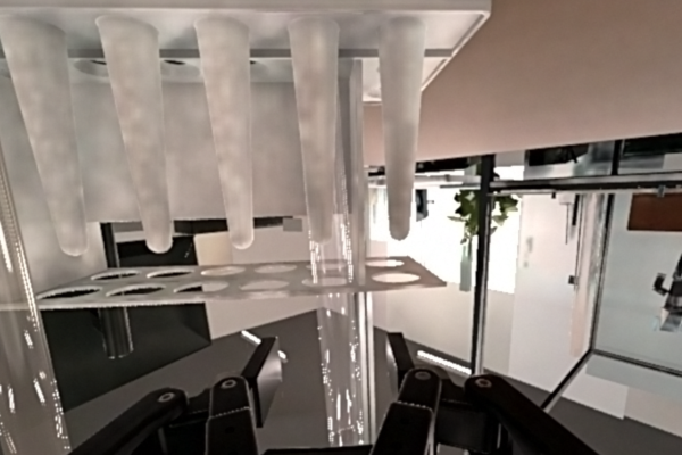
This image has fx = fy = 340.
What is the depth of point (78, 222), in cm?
11.2
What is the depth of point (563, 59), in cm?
15.0
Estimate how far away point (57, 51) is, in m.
0.102
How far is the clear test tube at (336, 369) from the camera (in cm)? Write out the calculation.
Real span: about 1.7 cm
Edge pixels: (322, 370), (359, 368)
Span in pixels = sqrt((359 - 322)^2 + (370 - 368)^2) = 37 px
Depth = focal length * real span / span in pixels = 340 * 1.7 / 37 = 15.6 cm
